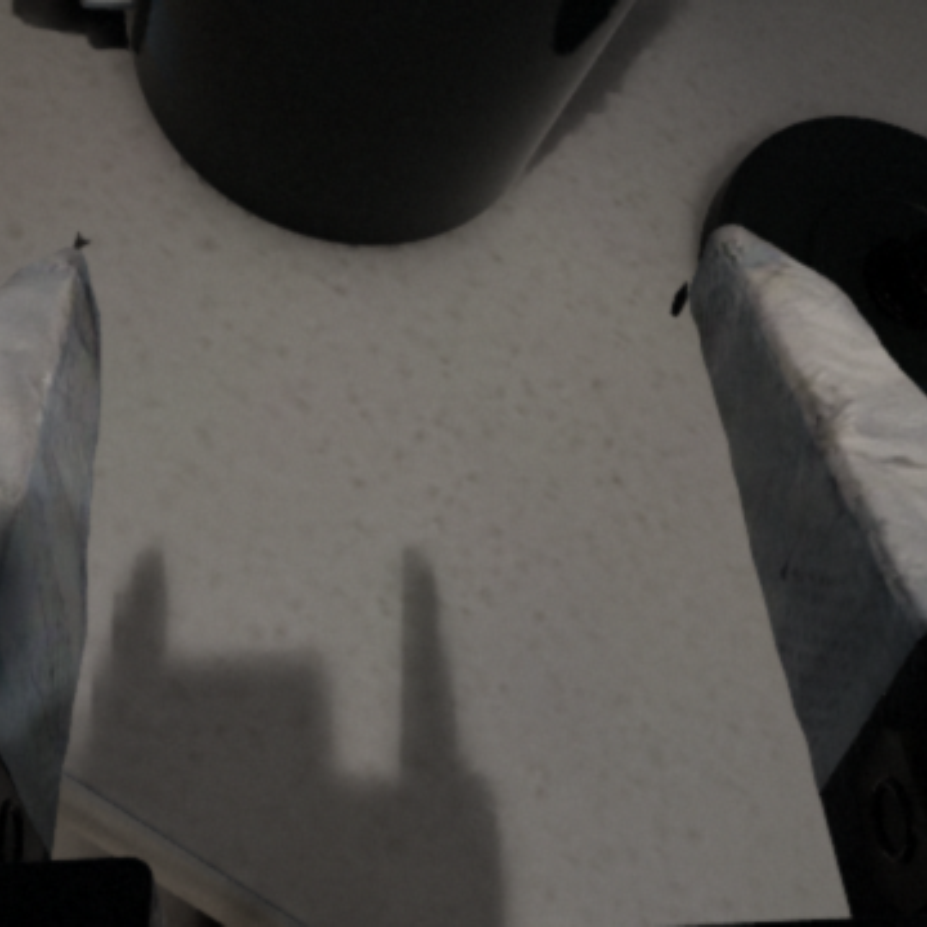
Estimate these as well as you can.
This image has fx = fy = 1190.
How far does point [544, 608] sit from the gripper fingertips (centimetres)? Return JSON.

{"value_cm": 24.9}

